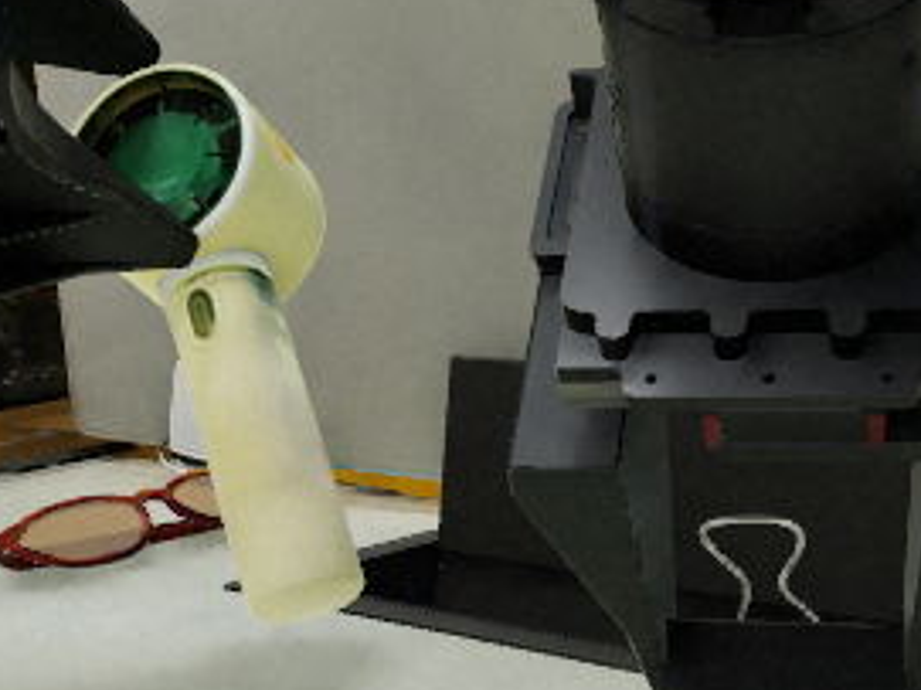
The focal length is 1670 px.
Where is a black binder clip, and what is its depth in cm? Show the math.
Pixel: (711, 671)
Edges: (666, 644), (904, 644)
Size in pixels = 904 - 666 = 238 px
True size ≈ 4.9 cm
Depth = focal length * true size / size in pixels = 1670 * 4.9 / 238 = 34.4 cm
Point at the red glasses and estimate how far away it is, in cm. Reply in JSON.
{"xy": [96, 535], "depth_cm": 66.7}
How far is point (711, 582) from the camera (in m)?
0.619
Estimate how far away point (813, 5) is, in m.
0.247
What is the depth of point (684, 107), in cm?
26.5
